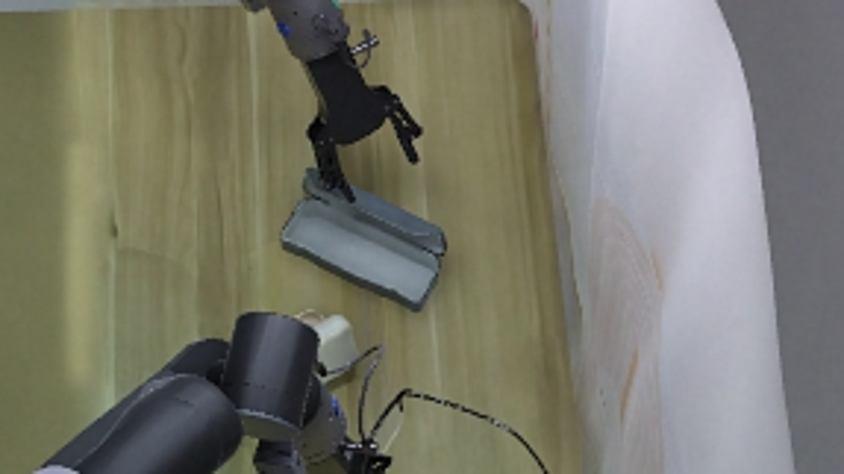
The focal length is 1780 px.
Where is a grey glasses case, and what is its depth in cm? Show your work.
Position in the image: (392, 254)
Edge pixels: (294, 206), (437, 275)
Apparent size = √((437 - 294)² + (275 - 206)²) = 159 px
Actual size ≈ 16.0 cm
Depth = focal length × actual size / apparent size = 1780 × 16.0 / 159 = 179.1 cm
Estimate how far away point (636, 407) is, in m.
1.393
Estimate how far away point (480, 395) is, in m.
1.775
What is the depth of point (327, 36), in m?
1.576
